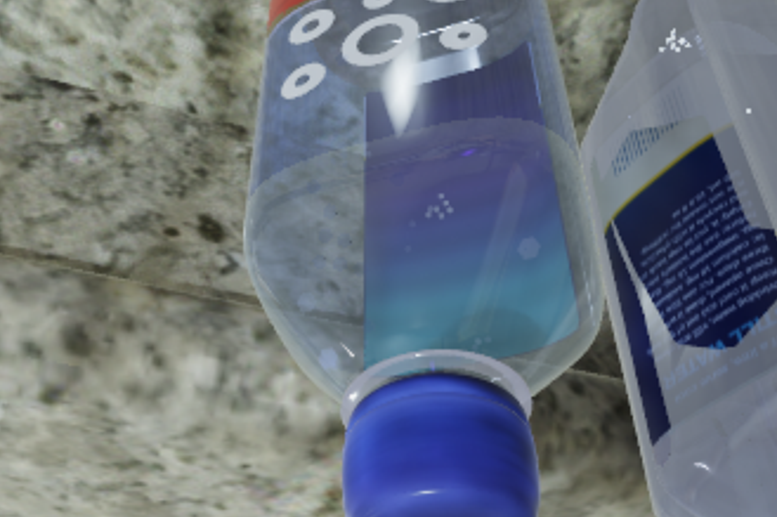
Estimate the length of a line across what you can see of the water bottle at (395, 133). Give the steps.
Actual span ≈ 5.6 cm
Opposite edges: (250, 165), (566, 97)
Span in the image = √((566 − 250)² + (165 − 97)²) = 323 px
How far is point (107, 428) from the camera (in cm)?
23.0
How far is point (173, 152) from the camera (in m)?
0.283
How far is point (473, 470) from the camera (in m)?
0.131
